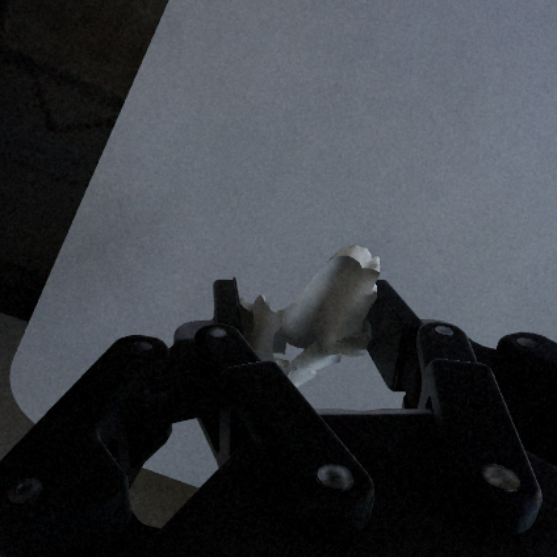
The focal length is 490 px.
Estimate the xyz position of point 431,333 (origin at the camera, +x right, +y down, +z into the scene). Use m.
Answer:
(0.038, 0.014, 0.129)

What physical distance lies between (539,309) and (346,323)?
17.7 centimetres

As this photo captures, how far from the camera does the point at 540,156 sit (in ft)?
0.83

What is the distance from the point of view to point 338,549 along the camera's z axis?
0.07 meters

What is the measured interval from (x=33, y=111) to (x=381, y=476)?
850 mm

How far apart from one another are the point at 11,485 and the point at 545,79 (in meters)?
0.26

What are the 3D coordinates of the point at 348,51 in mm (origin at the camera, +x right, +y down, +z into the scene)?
(29, -96, 226)

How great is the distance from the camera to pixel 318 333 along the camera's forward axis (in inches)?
6.29

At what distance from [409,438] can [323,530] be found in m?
0.03

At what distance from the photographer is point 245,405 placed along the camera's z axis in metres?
0.09

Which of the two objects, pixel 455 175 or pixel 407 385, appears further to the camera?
pixel 455 175

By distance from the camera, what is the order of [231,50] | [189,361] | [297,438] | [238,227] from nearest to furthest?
1. [297,438]
2. [189,361]
3. [231,50]
4. [238,227]

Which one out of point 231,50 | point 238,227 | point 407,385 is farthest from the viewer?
point 238,227

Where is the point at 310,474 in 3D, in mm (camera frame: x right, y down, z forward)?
(5, 30, 73)

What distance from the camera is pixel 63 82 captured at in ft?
2.50

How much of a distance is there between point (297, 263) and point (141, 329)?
9.0 cm

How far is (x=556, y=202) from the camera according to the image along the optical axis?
264 mm

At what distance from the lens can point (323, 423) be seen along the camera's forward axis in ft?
0.28

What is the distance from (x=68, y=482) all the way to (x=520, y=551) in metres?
0.07

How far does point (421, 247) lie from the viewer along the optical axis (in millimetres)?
263

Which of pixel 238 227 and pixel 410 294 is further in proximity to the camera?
pixel 410 294

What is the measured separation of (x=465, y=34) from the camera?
0.23 meters

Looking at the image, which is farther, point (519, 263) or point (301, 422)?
point (519, 263)
